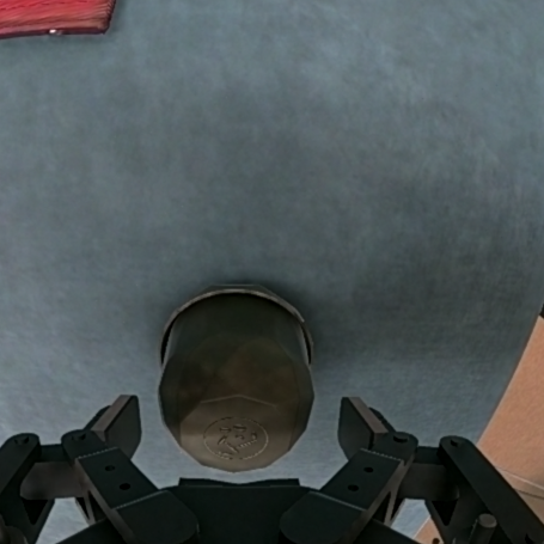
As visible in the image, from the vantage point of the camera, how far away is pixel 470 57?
0.483 ft

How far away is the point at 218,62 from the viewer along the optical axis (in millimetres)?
145

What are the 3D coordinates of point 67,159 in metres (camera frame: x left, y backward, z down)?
(0.099, -0.154, -0.060)

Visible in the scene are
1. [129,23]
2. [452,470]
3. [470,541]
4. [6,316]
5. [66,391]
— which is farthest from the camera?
[66,391]

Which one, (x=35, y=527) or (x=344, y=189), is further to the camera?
(x=344, y=189)

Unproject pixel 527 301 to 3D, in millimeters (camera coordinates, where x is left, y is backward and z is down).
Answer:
(-177, -205, 12)

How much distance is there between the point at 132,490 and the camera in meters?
0.061

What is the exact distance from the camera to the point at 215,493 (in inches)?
2.80

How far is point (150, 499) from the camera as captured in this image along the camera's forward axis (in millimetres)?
56

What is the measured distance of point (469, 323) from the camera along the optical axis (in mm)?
207

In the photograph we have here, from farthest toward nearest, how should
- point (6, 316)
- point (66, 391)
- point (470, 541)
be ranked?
point (66, 391)
point (6, 316)
point (470, 541)

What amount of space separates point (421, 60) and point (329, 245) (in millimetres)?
110

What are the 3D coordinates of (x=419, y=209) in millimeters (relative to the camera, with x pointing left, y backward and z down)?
(-77, -178, -35)

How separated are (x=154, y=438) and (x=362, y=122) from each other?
0.775 feet

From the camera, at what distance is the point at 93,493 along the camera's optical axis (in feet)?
0.203

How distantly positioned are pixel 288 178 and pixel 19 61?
153mm

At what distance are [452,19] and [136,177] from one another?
18.0 cm

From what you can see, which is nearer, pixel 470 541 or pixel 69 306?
pixel 470 541

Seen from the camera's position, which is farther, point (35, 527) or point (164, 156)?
point (164, 156)

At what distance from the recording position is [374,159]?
16.7cm

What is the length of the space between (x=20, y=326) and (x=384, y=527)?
0.726ft

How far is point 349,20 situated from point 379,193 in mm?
88

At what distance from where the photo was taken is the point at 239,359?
131 millimetres
